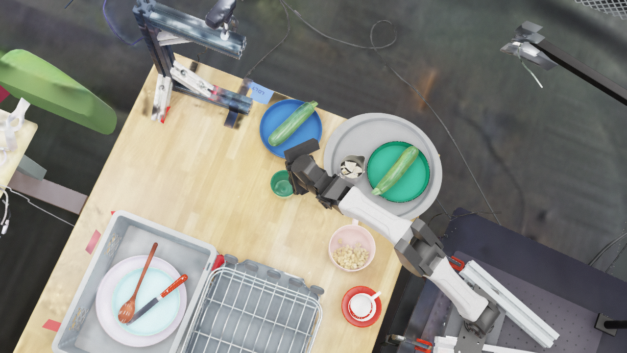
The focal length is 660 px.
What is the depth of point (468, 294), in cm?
158.7
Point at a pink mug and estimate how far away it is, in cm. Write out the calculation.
Location: (360, 235)
Opposite edges: (332, 262), (370, 233)
Apparent size = √((370 - 332)² + (262 - 233)²) = 48 px
True size ≈ 13.1 cm
Distance from the camera = focal length × true size / apparent size = 660 × 13.1 / 48 = 180.1 cm
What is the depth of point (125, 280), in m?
1.805
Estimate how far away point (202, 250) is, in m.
1.784
